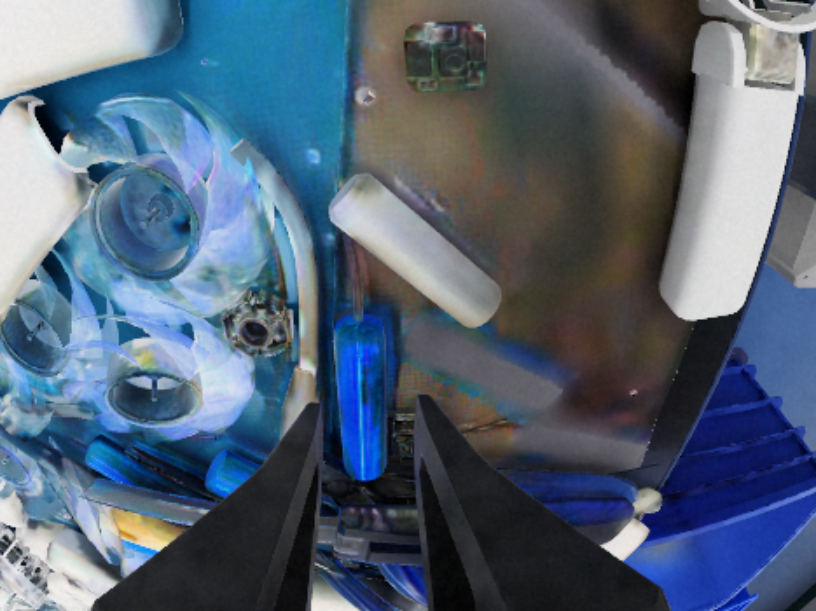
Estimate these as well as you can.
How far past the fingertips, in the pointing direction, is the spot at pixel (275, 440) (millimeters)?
13 mm

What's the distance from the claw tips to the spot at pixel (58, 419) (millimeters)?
112 mm

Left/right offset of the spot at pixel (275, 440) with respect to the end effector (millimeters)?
left: 28 mm

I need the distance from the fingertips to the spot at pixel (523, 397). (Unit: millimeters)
47 mm

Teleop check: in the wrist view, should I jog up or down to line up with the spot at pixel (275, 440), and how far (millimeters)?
down: 24 mm

